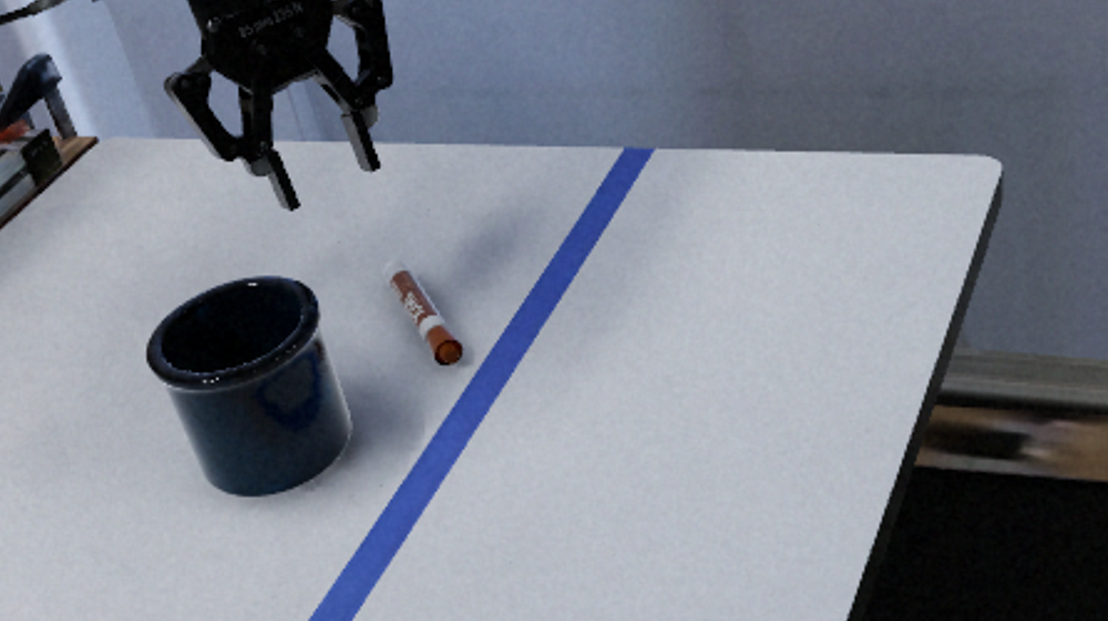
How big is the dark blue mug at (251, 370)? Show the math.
True span ≈ 13.1 cm
Endpoints: (210, 288), (307, 481)
Span in pixels = sqrt((307 - 210)^2 + (481 - 288)^2) = 216 px
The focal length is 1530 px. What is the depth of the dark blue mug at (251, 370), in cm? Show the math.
Depth = focal length * true span / span in pixels = 1530 * 13.1 / 216 = 92.8 cm
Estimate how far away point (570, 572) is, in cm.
78.4
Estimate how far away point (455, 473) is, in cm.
87.2
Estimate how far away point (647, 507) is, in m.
0.808
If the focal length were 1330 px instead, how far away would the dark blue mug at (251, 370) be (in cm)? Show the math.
Depth = focal length * true span / span in pixels = 1330 * 13.1 / 216 = 80.7 cm
